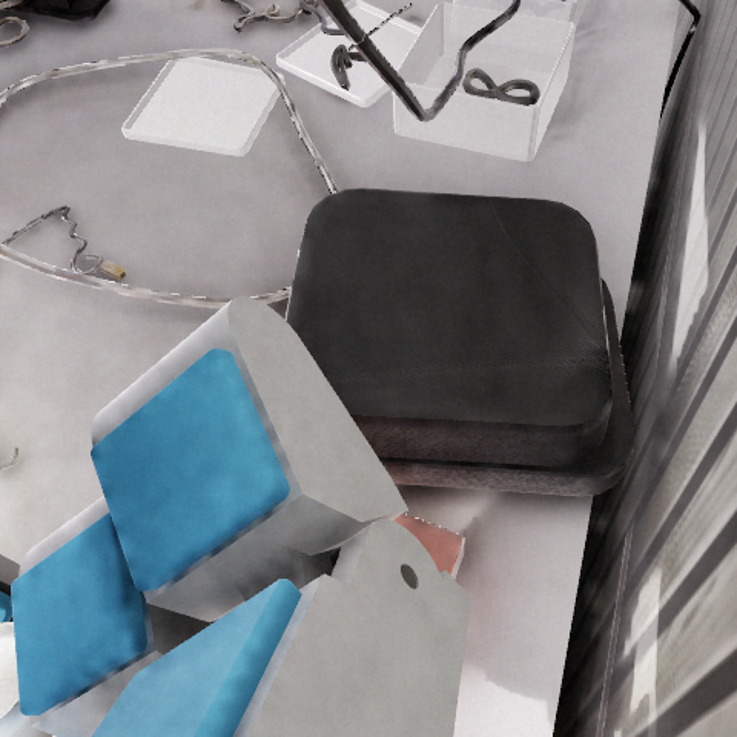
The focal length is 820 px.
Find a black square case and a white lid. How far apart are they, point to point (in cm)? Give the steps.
Black square case: pixel (461, 321), depth ≈ 24.7 cm
White lid: pixel (194, 108), depth ≈ 35.5 cm
Gap across the image ≈ 14.6 cm
Depth gap = 35.5 - 24.7 = 10.8 cm
Distance = √(gap across the image² + depth gap²) = √(14.6² + 10.8²) = 18.2 cm
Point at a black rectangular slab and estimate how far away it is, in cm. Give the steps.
Location: (79, 14)
Opposite edges: (10, 11), (101, 11)
Apparent size = 101 - 10 = 91 px
Actual size ≈ 4.5 cm
Distance from the camera = focal length · actual size / apparent size = 820 · 4.5 / 91 = 40.5 cm
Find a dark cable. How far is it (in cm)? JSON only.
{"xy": [396, 82], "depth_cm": 18.1}
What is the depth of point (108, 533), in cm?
10.3
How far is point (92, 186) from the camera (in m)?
0.333
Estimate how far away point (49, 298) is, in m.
0.302
